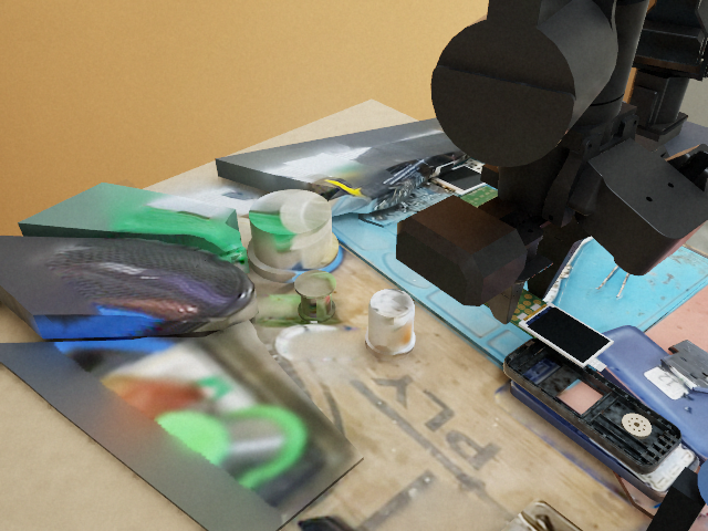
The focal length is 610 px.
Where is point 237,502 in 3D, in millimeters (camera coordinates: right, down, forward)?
(-67, 137, 354)

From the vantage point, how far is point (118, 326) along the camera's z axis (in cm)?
45.1

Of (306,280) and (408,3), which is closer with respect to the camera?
(306,280)

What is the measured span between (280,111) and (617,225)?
84.4 centimetres

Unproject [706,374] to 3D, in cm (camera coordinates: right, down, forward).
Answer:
(23.8, 7.4, 41.5)

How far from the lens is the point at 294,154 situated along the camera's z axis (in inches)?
25.04

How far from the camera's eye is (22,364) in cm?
43.8

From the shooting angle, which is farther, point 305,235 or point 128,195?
point 128,195

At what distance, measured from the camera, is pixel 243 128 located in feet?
3.38

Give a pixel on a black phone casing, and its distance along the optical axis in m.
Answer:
[618, 420], 0.383 m

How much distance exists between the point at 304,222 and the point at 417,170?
16.2 centimetres

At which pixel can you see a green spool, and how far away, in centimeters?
[310, 287], 46.5 centimeters

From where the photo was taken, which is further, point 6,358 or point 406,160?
point 406,160

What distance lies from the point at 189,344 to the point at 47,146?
51.4cm

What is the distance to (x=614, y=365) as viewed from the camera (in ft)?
1.39

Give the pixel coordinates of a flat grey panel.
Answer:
(233,407)

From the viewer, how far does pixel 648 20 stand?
0.61 meters

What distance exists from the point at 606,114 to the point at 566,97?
97 millimetres

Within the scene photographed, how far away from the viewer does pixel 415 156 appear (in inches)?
24.86

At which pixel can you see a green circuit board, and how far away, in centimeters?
(531,302), 41.5 centimeters

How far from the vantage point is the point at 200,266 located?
0.49 m
